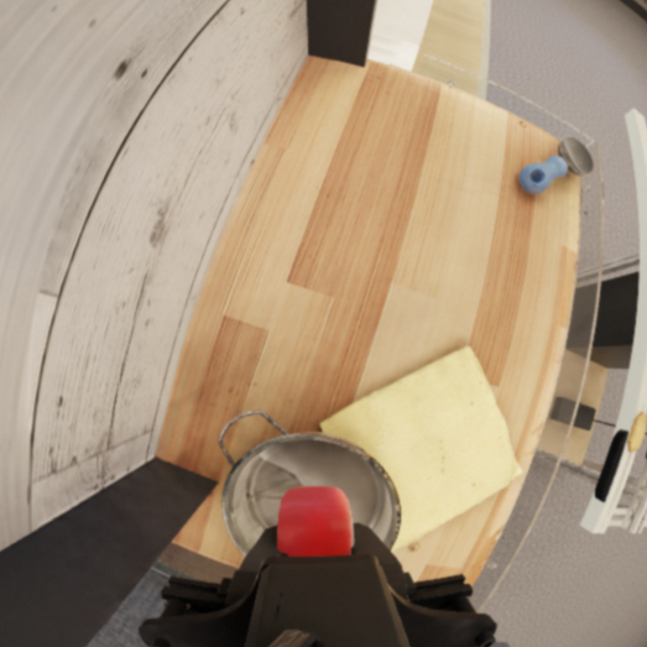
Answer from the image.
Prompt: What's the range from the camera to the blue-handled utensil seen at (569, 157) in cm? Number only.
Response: 21.7

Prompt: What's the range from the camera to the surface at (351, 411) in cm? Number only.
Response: 19.3

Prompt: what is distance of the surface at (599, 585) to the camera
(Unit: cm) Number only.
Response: 74.8

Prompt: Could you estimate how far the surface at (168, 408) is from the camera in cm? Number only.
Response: 19.6

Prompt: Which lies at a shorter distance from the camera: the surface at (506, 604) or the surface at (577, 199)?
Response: surface at (577, 199)

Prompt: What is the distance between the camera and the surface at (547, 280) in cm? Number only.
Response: 21.0

